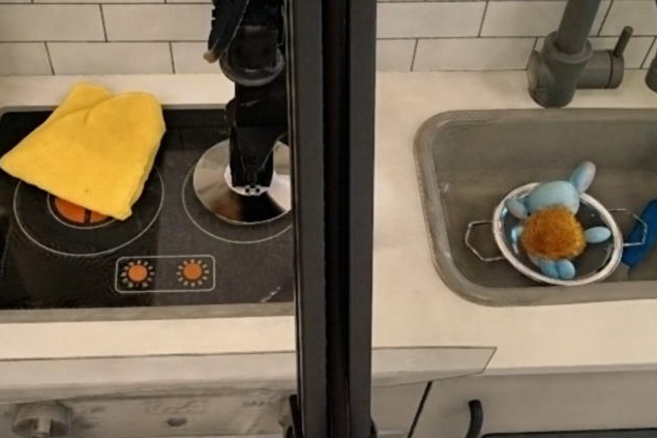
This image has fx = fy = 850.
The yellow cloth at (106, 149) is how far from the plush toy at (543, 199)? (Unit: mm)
337
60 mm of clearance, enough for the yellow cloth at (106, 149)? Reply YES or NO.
NO.
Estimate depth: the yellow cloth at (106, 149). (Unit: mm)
629
